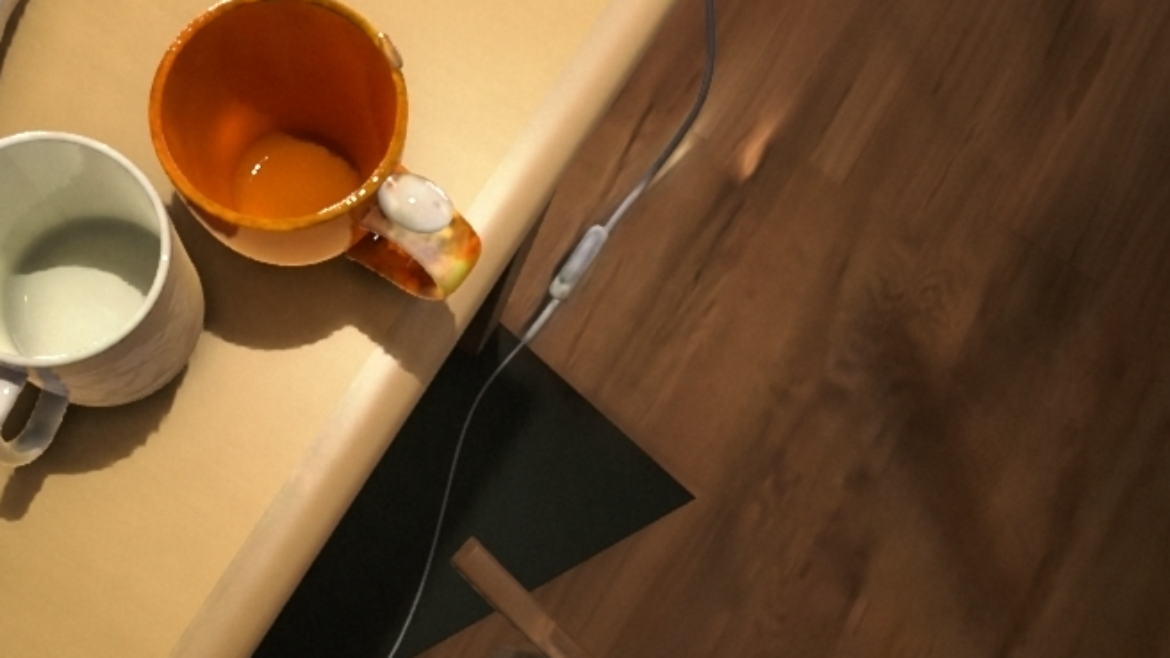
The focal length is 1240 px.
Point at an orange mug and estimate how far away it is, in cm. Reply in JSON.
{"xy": [243, 104], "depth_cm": 47.8}
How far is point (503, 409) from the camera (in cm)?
126.9
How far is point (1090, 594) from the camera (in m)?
1.287
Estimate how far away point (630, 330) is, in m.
1.307
